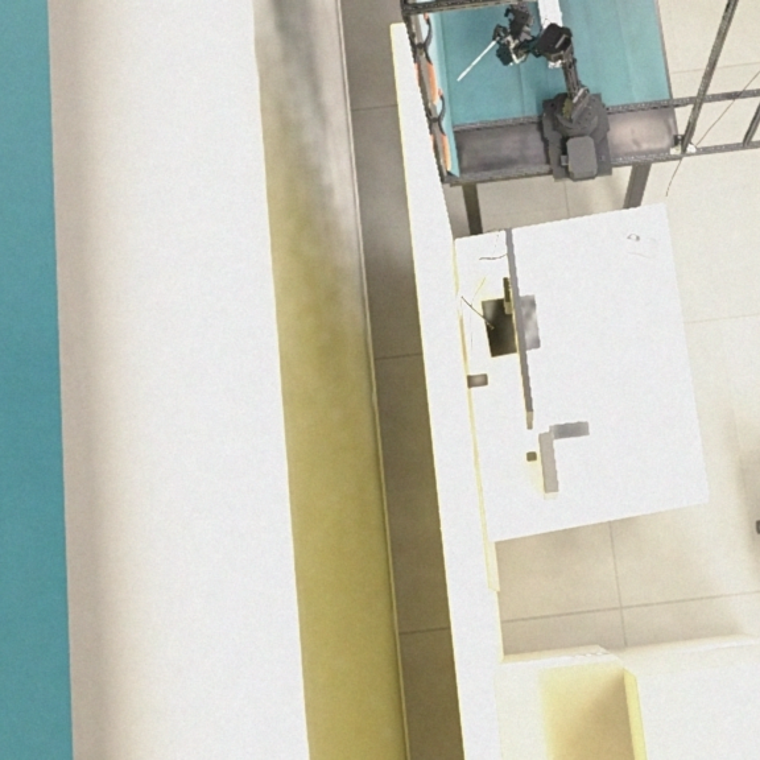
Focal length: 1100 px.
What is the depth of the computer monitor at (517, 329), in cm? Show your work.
Real size ~ 16.3 cm
Endpoints: (486, 335), (539, 325)
Size in the image = sqrt((539 - 486)**2 + (335 - 325)**2) = 54 px
Distance = focal length * real size / size in the image = 1100 * 16.3 / 54 = 332.0 cm
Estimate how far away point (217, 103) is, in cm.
212.8
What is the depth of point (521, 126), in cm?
348.7
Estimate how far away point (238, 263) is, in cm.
214.8
